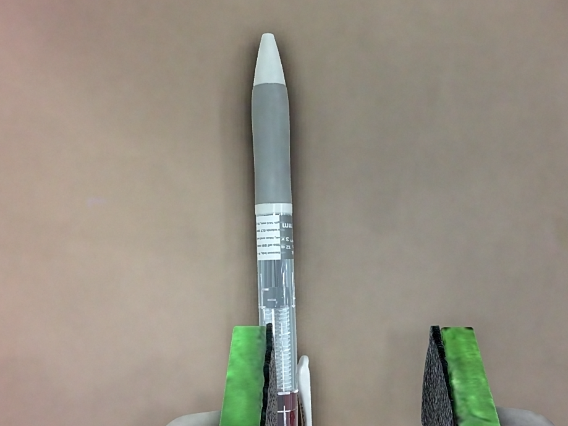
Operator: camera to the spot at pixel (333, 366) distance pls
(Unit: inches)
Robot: 9.0 inches
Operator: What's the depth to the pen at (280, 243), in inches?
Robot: 8.7 inches
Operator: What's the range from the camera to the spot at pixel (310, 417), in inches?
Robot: 8.8 inches
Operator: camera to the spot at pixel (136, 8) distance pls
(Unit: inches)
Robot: 9.4 inches
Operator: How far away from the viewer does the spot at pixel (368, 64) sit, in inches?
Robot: 9.3 inches
